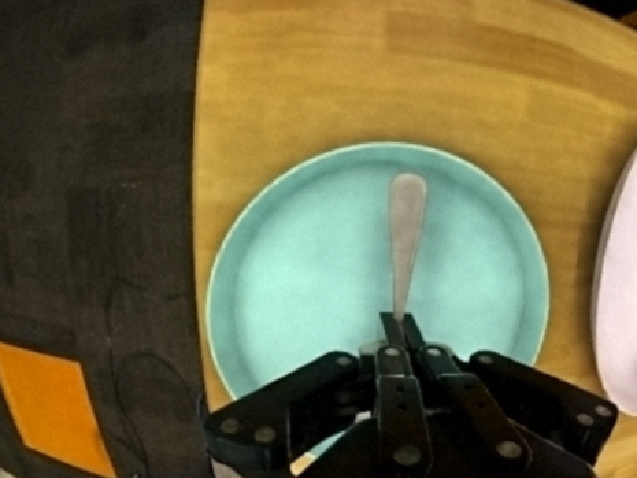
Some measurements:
Operator: I want to know how far the spot at (278,280) is from the silver spoon @ (404,255).
A) 13.8 centimeters B) 1.9 centimeters C) 7.1 centimeters D) 3.7 centimeters
Robot: C
Operator: If you measured straight from the spot at (571,428) to the spot at (422,458) with a ruler, what would you get?
A) 2.5 centimeters B) 5.1 centimeters C) 20.7 centimeters D) 10.3 centimeters
Robot: B
Operator: Can you tell how far the spot at (422,458) is from the camera?
A) 6.5 centimeters B) 2.9 centimeters
Robot: A
Operator: How far off is the spot at (337,326) from the spot at (477,207)?
A) 4.8 centimeters B) 20.6 centimeters C) 10.0 centimeters
Robot: C
Operator: Estimate the distance between the camera and the silver spoon @ (404,255).
A) 15.0 centimeters B) 22.3 centimeters
Robot: A
Operator: Which is the more distant of the spot at (477,207) and the spot at (513,397)?
A) the spot at (477,207) B) the spot at (513,397)
Robot: A
Operator: Work out how far the spot at (606,348) is from the spot at (513,397).
A) 10.4 centimeters B) 15.8 centimeters
Robot: B
Operator: Distance of the spot at (571,428) from the lens?
A) 17.4 centimeters B) 7.4 centimeters C) 11.3 centimeters
Robot: B
